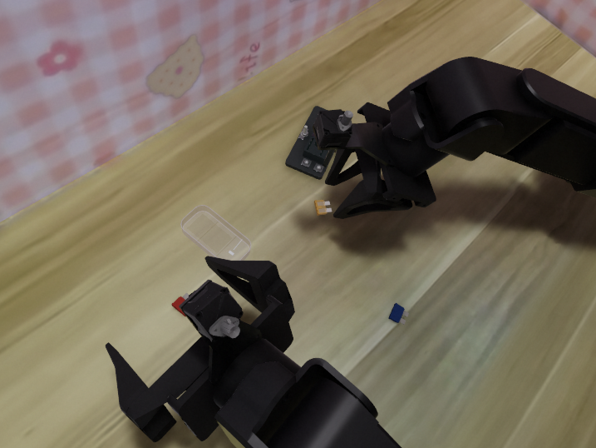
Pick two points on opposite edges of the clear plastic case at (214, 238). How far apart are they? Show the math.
True size ≈ 4.0 cm
Edges: (204, 251), (227, 222)
Size in the image = √((227 − 204)² + (251 − 222)²) = 37 px
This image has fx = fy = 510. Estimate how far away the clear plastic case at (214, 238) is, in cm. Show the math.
Distance from the camera = focal length × true size ÷ size in the image = 510 × 4.0 ÷ 37 = 55.1 cm
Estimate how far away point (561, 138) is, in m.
0.470
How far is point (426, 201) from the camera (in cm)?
48.4
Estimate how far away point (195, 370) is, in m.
0.357
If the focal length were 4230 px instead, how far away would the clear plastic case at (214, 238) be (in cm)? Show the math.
Distance from the camera = focal length × true size ÷ size in the image = 4230 × 4.0 ÷ 37 = 457.3 cm
